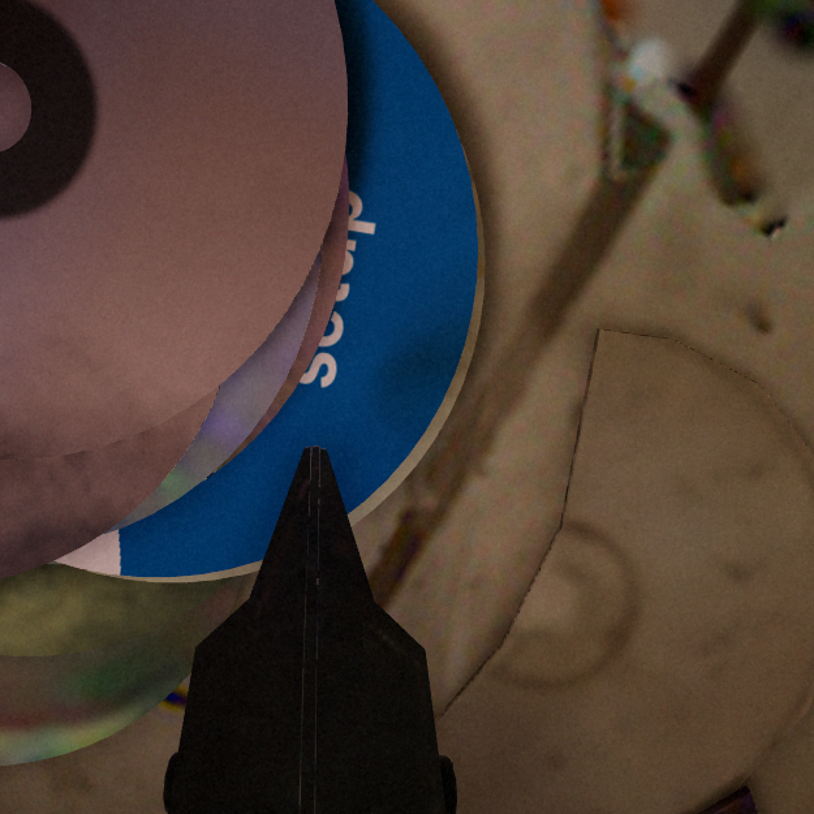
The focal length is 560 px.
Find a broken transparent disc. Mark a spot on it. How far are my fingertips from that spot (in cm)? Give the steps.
Where the fingertips would meet: at (316, 444), depth ≈ 9.1 cm
Broken transparent disc: at (703, 593), depth ≈ 11.5 cm
Ahead = object depth - fingertip depth = 11.5 - 9.1 = 2.4 cm
Right of the fingertips ≈ 7.9 cm
Down from the fingertips ≈ 3.4 cm
Distance = √(ahead² + right² + down²) = √(2.4² + 7.9² + 3.4²) = 8.9 cm
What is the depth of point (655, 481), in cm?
11.2
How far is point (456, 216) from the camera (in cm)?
10.0
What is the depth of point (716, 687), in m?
0.12
